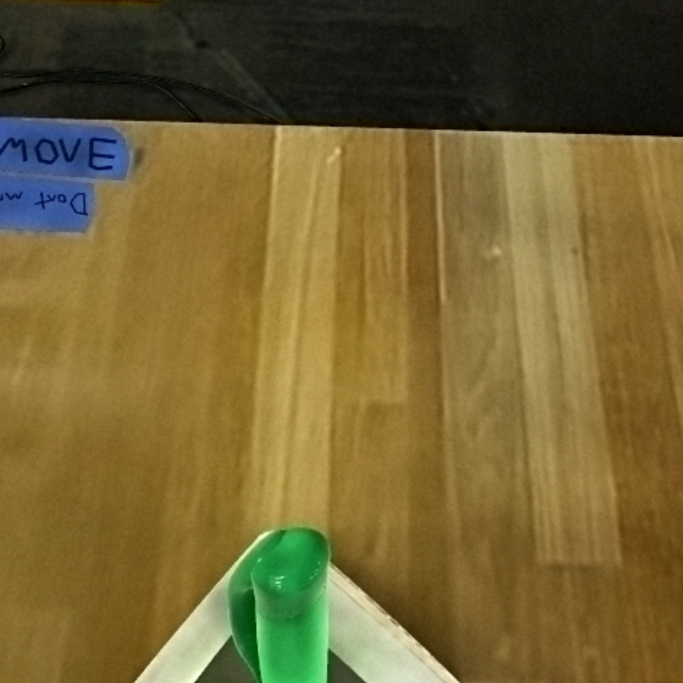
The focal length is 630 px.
quick check: the spot at pixel x=418, y=97 or the spot at pixel x=456, y=264 closer to cam?
The spot at pixel x=456, y=264
In this image, which is closer: the spot at pixel x=67, y=247 or the spot at pixel x=186, y=65?
The spot at pixel x=67, y=247
For this image, determine the depth of the spot at pixel x=569, y=438. Measure in m. Roughly is fine.
0.22 m
What is the distance between the camera and the spot at pixel x=317, y=512, in m? Roughly is fine.
0.21 m
depth of the spot at pixel x=265, y=320
Measure in m. Roughly is fine.
0.23 m
